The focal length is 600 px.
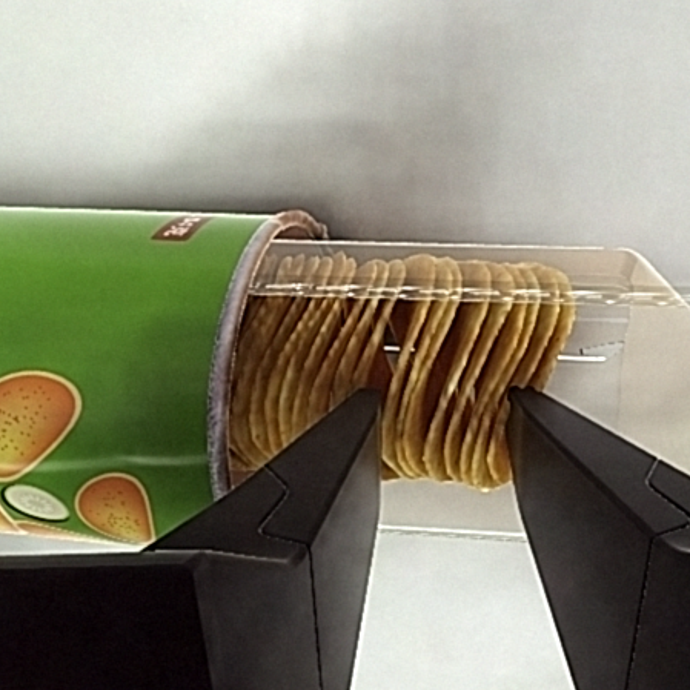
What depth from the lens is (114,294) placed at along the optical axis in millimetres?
102

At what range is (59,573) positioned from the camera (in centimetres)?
3.5

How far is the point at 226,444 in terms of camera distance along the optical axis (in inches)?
3.70

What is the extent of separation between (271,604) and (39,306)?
0.244 ft

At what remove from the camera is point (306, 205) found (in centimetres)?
14.6

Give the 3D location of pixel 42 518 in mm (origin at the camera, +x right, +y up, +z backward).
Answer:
(-49, -29, -112)

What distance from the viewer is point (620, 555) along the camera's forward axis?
2.38 inches

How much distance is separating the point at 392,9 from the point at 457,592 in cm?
15.9

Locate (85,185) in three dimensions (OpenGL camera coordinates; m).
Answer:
(-0.062, 0.040, -0.159)

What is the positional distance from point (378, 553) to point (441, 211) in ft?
0.346

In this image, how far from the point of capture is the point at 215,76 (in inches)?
5.50

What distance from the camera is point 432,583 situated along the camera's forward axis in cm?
18.4

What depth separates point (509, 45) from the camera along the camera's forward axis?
0.121 metres

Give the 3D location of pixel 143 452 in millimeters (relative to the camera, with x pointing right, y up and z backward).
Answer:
(-29, -16, -98)

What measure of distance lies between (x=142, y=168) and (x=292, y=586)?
4.98 inches

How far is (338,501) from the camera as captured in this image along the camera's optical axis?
68mm
